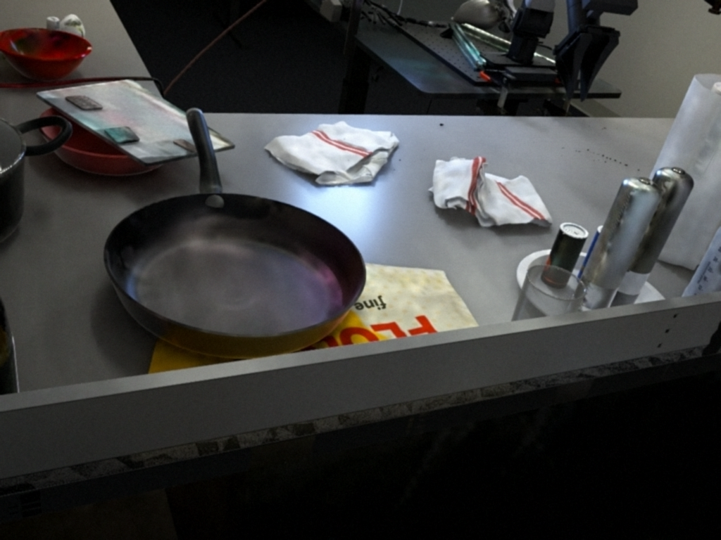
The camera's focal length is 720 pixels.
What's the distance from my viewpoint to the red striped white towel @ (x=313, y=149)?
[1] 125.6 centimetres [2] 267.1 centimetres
1
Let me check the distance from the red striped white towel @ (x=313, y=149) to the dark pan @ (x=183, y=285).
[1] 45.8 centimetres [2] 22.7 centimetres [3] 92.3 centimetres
1
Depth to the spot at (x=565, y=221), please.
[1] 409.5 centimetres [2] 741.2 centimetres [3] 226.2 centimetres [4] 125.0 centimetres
4
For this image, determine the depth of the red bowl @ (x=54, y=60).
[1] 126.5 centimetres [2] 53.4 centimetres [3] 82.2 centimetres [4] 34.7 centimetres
1
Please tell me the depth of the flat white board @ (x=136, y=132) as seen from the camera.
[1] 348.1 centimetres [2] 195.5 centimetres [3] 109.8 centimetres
3
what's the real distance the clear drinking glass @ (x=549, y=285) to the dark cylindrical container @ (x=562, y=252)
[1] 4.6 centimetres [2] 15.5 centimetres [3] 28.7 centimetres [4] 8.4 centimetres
2
